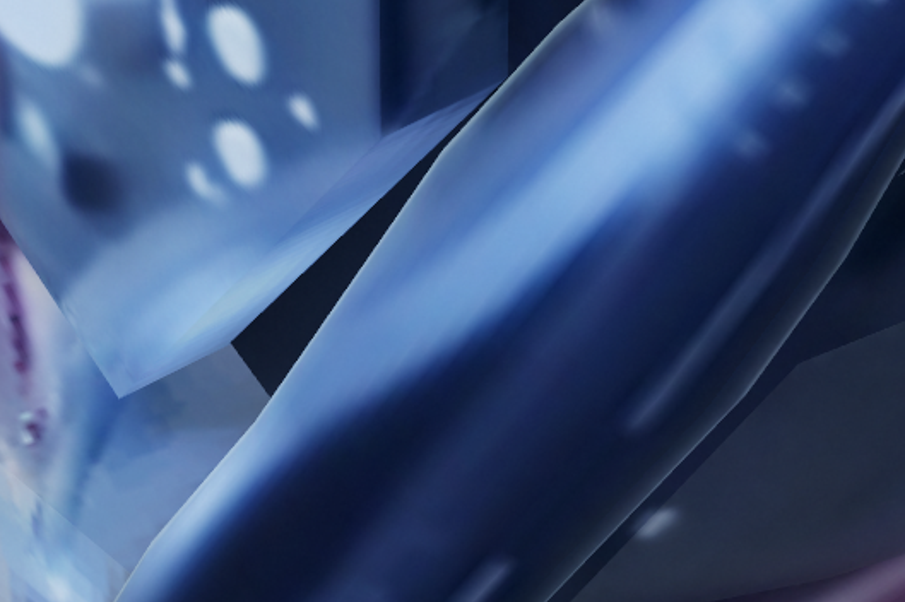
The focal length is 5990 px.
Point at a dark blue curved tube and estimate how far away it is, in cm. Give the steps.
Position in the image: (568, 218)
Opposite edges: (378, 242), (653, 489)
Size in the image = √((653 − 378)² + (489 − 242)²) = 370 px
Physical size ≈ 3.3 cm
Distance = focal length × physical size ÷ size in the image = 5990 × 3.3 ÷ 370 = 53.4 cm
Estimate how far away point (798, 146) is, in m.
0.517
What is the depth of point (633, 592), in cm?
64.8
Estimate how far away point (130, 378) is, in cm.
66.1
